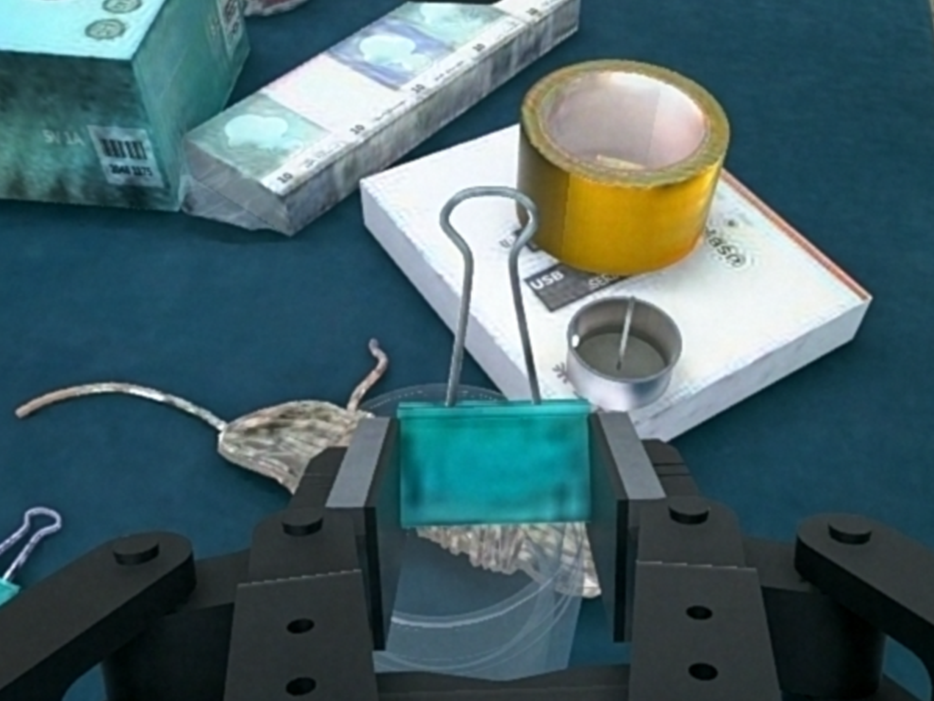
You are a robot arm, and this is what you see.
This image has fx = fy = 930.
Straight-line range from the fingertips to the small silver round container @ column 637, row 360: 27 centimeters.
Seen from the wrist camera, the tape roll @ column 646, row 238 is offset from the fingertips by 8 centimeters right.
